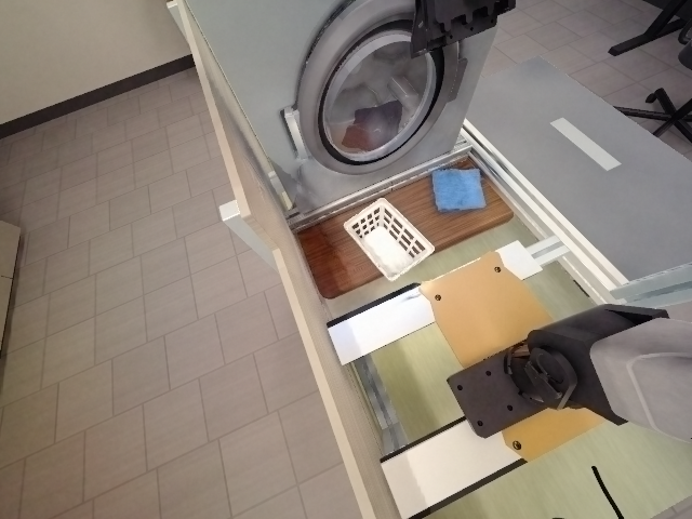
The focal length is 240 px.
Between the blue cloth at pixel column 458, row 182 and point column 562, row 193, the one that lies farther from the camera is point column 562, row 193.
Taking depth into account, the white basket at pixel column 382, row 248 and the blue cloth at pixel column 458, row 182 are 23.4 cm apart.
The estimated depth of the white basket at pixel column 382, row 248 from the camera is 50.9 cm.
